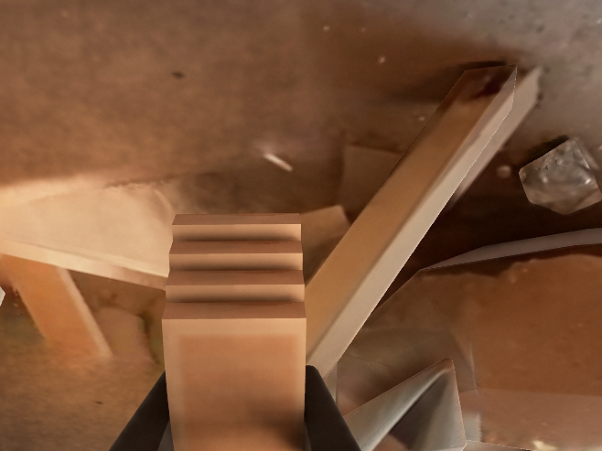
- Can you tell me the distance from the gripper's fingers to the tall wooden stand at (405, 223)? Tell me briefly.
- Measured from the fingertips, the tall wooden stand at (405, 223) is 45.0cm away.
